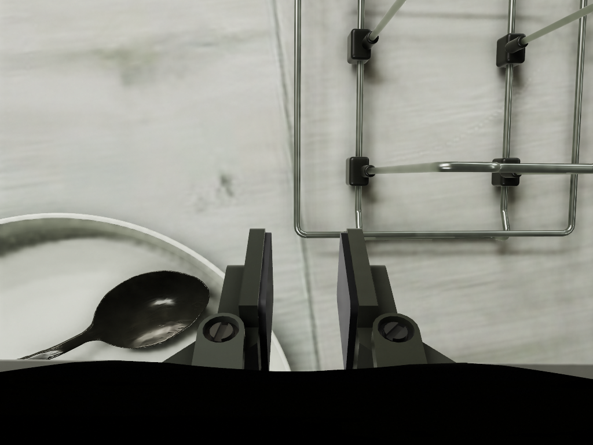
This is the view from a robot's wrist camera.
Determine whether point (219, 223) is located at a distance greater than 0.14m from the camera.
yes
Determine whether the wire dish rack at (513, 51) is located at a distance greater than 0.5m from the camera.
no
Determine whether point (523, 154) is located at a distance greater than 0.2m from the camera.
yes
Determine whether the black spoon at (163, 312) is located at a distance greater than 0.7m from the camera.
no
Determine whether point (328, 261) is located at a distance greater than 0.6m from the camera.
no
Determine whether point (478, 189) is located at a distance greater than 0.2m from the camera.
yes
